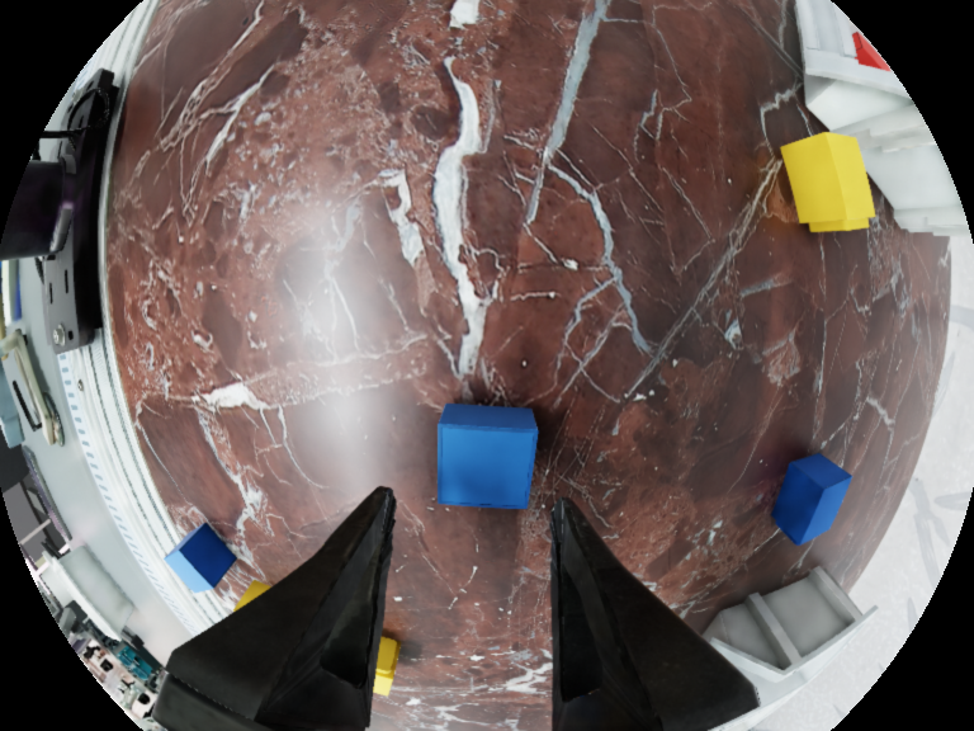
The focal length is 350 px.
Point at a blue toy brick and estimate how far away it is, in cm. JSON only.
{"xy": [467, 435], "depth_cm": 10.8}
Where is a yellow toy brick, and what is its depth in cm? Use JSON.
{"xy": [833, 193], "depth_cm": 7.9}
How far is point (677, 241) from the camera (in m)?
0.114
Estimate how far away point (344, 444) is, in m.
0.136
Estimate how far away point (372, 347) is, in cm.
12.6
